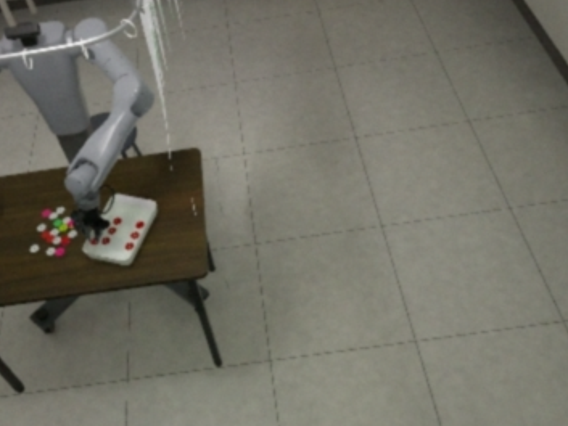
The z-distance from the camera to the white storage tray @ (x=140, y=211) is 229 cm.
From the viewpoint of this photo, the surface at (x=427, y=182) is 325 cm away.
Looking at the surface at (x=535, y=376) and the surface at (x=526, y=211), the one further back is the surface at (x=526, y=211).
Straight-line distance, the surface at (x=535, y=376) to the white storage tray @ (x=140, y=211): 163 cm.
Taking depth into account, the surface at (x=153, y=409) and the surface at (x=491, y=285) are 151 cm apart.
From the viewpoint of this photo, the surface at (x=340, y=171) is 334 cm away.
